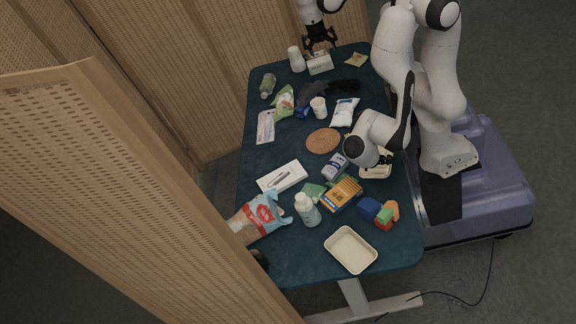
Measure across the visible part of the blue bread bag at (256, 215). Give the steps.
Physical size ~ 13.8 cm
Opposite edges: (248, 201), (267, 233)
Size in pixels = sqrt((267 - 248)**2 + (233 - 201)**2) = 37 px
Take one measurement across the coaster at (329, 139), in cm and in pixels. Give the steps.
Physical size ~ 15.5 cm
Opposite edges: (306, 146), (339, 135)
Size in pixels = sqrt((339 - 306)**2 + (146 - 135)**2) = 35 px
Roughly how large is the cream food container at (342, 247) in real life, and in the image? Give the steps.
Physical size ~ 17.0 cm
Opposite edges: (334, 232), (367, 266)
Size in pixels = sqrt((367 - 334)**2 + (266 - 232)**2) = 47 px
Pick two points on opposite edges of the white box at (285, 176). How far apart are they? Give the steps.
Physical size ~ 19.1 cm
Opposite edges: (261, 190), (303, 167)
Size in pixels = sqrt((303 - 261)**2 + (190 - 167)**2) = 48 px
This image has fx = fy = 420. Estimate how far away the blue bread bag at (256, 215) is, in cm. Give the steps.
Depth = focal length * physical size / size in pixels = 420 * 13.8 / 37 = 156.6 cm
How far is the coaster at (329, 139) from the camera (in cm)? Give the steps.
Depth = focal length * physical size / size in pixels = 420 * 15.5 / 35 = 186.0 cm
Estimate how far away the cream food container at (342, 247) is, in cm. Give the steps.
Depth = focal length * physical size / size in pixels = 420 * 17.0 / 47 = 151.9 cm
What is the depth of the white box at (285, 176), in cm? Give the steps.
Depth = focal length * physical size / size in pixels = 420 * 19.1 / 48 = 167.1 cm
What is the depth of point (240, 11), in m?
2.468
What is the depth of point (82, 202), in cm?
96.3
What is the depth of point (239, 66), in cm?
268.2
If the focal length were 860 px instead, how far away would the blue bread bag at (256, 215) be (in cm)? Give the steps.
Depth = focal length * physical size / size in pixels = 860 * 13.8 / 37 = 320.8 cm
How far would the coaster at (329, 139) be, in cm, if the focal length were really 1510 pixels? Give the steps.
Depth = focal length * physical size / size in pixels = 1510 * 15.5 / 35 = 668.7 cm
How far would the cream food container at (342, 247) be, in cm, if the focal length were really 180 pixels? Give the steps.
Depth = focal length * physical size / size in pixels = 180 * 17.0 / 47 = 65.1 cm
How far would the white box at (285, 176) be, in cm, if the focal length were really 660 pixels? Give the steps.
Depth = focal length * physical size / size in pixels = 660 * 19.1 / 48 = 262.6 cm
